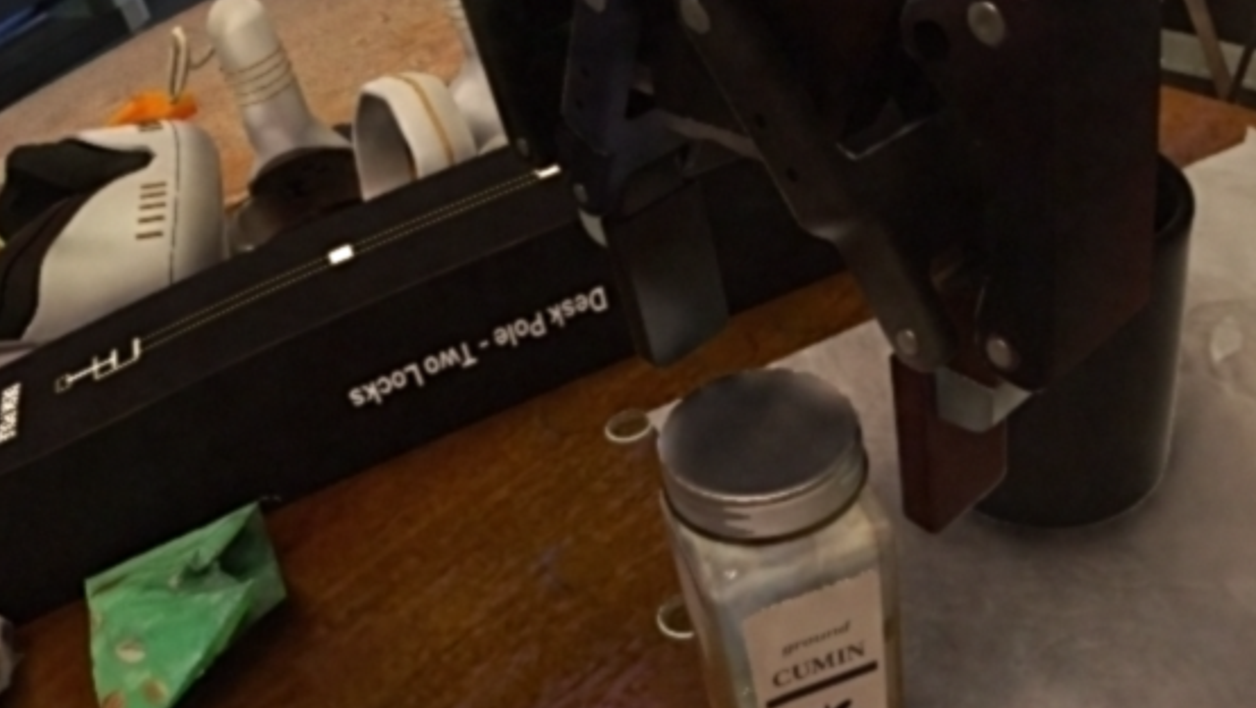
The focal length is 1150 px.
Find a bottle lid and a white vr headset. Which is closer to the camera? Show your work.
Bottle lid: pixel (808, 430), depth ≈ 22.8 cm
White vr headset: pixel (148, 203), depth ≈ 46.0 cm
Comparison: 22.8 < 46.0
Closer to the camera: bottle lid
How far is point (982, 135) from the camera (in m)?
0.13
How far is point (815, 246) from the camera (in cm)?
44.0
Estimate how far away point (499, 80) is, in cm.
22.4
